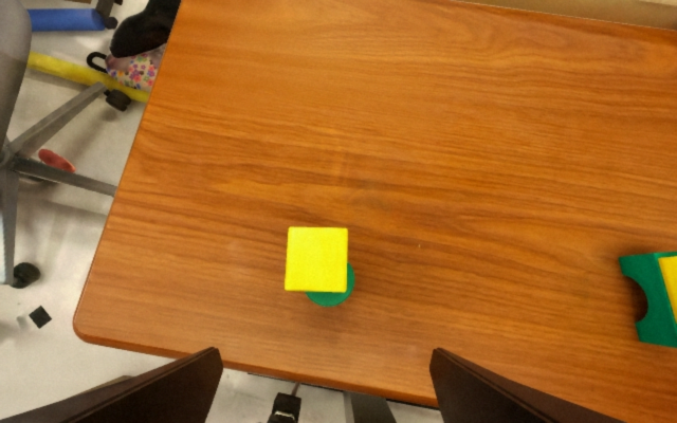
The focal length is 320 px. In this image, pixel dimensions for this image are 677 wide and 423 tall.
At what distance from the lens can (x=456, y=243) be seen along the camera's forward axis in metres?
0.24

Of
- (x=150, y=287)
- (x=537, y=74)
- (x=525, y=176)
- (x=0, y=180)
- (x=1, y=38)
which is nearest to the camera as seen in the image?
(x=150, y=287)

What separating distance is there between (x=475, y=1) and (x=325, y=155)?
24.4cm

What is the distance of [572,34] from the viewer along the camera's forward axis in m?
0.29

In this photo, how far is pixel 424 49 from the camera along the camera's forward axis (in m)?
0.28

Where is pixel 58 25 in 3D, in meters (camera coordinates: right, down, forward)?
(-0.983, -0.652, 1.123)

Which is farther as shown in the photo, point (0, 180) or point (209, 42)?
point (0, 180)

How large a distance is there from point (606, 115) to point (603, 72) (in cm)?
4.2

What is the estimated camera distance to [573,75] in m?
0.28

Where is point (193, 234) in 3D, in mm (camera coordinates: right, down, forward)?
(-111, 17, 245)

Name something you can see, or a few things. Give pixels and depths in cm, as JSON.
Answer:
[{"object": "yellow cube", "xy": [304, 268], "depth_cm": 15.0}, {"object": "green rectangular arch block", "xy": [633, 265], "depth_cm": 22.8}, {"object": "blue roll", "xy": [43, 20], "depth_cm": 111.1}, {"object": "foam noodle", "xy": [78, 75], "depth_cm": 106.5}]

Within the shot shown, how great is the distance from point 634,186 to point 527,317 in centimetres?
14.0

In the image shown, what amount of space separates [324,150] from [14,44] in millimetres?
646

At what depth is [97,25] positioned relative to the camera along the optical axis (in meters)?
1.13

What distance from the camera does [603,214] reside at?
249 millimetres

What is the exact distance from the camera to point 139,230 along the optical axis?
245 mm

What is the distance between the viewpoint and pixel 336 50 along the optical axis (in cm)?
28.3

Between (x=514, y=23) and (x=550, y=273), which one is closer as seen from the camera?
(x=550, y=273)
